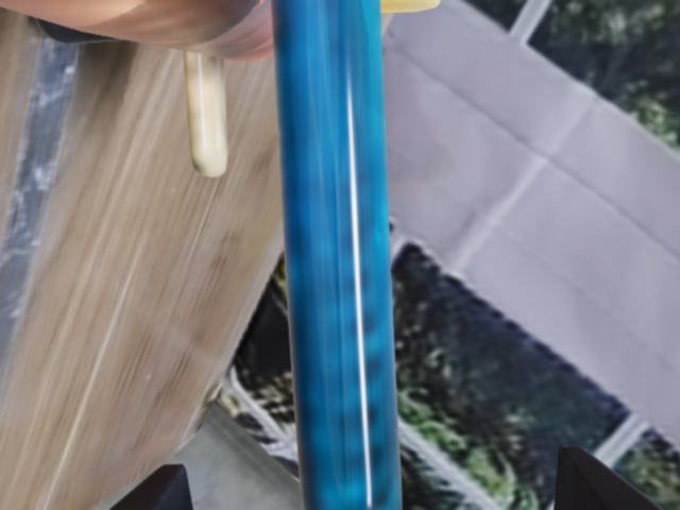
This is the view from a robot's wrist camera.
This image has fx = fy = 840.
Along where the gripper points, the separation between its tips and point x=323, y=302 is 11mm.
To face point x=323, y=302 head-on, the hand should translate 6mm left and 23mm up.
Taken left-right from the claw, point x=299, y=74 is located 9mm left.
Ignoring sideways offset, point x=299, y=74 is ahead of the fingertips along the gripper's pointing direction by 22mm.
